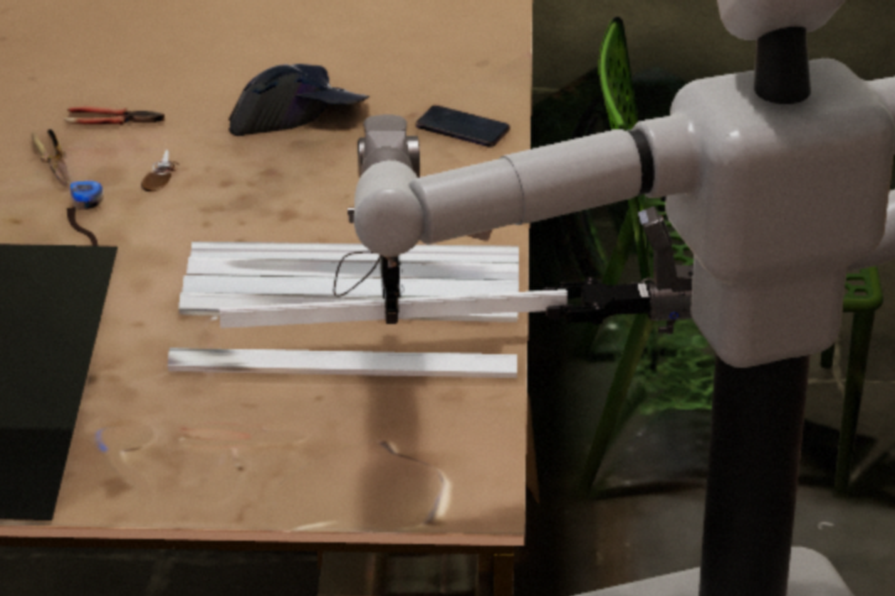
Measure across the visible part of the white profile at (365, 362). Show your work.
Actual size: about 49.5 cm
Endpoints: (168, 359), (517, 366)
Size in pixels = sqrt((517 - 168)^2 + (366 - 359)^2) = 349 px
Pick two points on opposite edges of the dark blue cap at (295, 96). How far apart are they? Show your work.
Actual size: about 9.9 cm
Endpoints: (289, 65), (301, 125)
Size in pixels = sqrt((301 - 289)^2 + (125 - 65)^2) = 61 px
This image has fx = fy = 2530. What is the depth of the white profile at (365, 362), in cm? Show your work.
Distance from the camera = focal length * actual size / size in pixels = 2530 * 49.5 / 349 = 358.8 cm
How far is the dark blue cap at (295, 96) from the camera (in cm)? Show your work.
Distance from the camera = focal length * actual size / size in pixels = 2530 * 9.9 / 61 = 410.6 cm
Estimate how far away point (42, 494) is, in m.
3.356
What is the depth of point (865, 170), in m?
3.223
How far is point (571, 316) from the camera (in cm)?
360.1
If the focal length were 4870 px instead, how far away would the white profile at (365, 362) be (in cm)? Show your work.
Distance from the camera = focal length * actual size / size in pixels = 4870 * 49.5 / 349 = 690.7 cm
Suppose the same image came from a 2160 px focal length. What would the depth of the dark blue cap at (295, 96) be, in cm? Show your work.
Distance from the camera = focal length * actual size / size in pixels = 2160 * 9.9 / 61 = 350.6 cm
